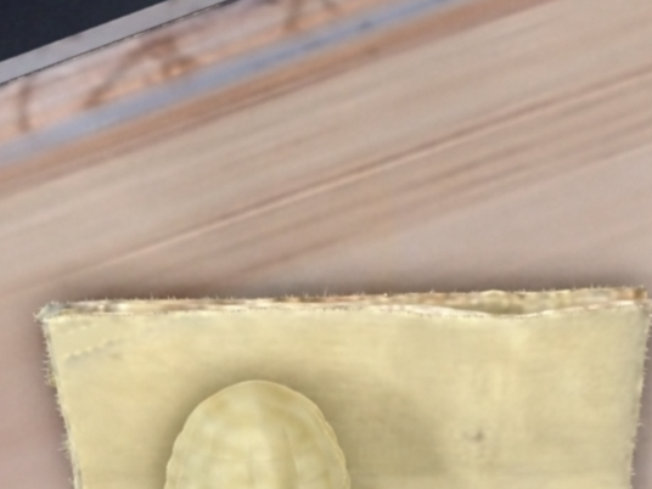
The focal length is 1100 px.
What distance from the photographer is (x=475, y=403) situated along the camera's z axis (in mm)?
200

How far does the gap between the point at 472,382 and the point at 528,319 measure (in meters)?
0.016

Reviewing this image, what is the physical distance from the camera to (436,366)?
7.75 inches

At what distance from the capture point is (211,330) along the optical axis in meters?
0.193

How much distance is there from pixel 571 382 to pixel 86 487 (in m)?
0.092

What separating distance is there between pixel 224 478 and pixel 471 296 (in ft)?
0.181

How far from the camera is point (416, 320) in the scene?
0.193 metres

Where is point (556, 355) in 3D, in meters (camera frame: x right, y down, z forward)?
(0.041, 0.020, 0.196)

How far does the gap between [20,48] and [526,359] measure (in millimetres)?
580

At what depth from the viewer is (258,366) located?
0.647 ft

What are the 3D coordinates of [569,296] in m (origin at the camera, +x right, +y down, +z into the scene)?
(0.044, 0.009, 0.198)

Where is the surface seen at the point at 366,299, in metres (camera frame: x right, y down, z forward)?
(0.007, 0.010, 0.197)

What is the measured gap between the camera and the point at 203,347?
0.194 m

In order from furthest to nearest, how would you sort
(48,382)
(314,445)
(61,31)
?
(61,31) > (48,382) > (314,445)

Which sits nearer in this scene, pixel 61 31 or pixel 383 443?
pixel 383 443

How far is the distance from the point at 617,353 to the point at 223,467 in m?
0.075

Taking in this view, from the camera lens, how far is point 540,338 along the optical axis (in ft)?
0.636

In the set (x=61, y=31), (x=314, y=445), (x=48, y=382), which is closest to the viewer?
(x=314, y=445)

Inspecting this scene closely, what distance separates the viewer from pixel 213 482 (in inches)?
6.89

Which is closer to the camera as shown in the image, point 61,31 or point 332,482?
point 332,482

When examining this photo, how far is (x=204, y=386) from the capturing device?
7.79 inches
